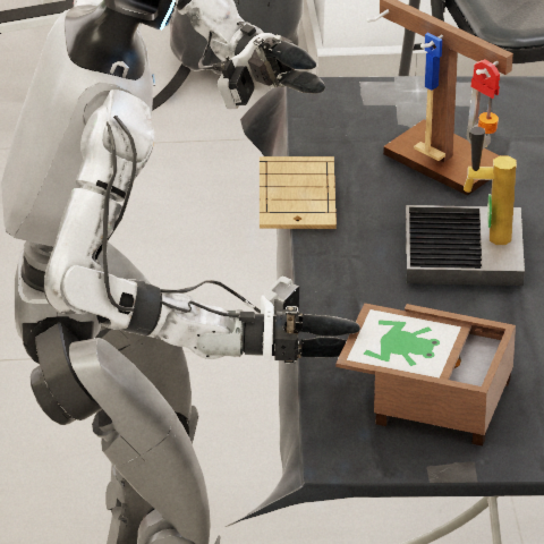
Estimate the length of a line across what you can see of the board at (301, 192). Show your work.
Actual span ≈ 10.3 cm
Edge pixels: (259, 192), (335, 192)
Span in the image = 335 - 259 = 76 px
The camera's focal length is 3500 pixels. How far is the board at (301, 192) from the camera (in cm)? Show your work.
Distance from the camera = focal length × actual span / span in the image = 3500 × 10.3 / 76 = 474.3 cm
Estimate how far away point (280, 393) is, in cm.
460.2
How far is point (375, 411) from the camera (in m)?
4.399
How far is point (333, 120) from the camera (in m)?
4.950
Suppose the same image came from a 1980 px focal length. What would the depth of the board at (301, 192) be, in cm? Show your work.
Distance from the camera = focal length × actual span / span in the image = 1980 × 10.3 / 76 = 268.3 cm
